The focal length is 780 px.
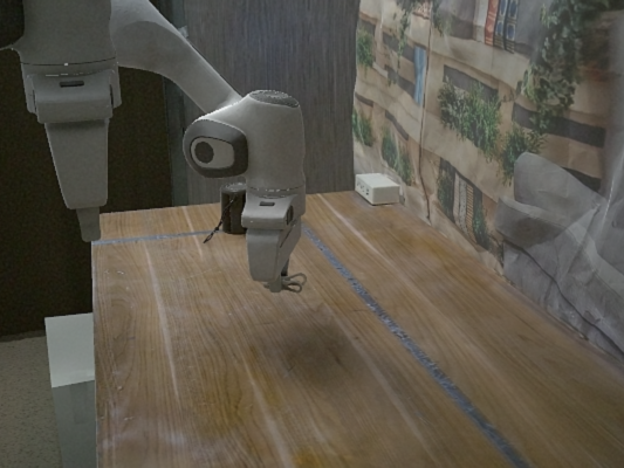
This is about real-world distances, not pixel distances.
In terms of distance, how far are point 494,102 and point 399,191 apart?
590mm

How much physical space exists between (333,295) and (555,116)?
0.49 m

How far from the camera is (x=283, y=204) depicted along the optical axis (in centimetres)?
109.9

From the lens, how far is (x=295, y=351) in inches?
47.01

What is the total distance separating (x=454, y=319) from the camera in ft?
4.23

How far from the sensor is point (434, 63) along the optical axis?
1578 millimetres

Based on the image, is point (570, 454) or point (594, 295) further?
point (594, 295)

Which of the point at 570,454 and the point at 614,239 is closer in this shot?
the point at 570,454

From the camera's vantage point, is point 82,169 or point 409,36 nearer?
point 82,169

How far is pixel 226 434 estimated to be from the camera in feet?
3.23

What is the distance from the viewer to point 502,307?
1334 millimetres

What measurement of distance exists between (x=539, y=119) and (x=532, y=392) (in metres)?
0.43

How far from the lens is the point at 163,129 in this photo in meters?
3.06

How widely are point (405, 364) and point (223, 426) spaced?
0.30 meters

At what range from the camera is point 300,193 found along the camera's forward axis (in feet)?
3.71

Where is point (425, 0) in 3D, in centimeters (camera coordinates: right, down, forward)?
(23.5, -48.4, 161.0)

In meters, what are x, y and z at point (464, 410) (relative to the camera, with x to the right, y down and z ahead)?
(0.202, 0.234, 1.031)
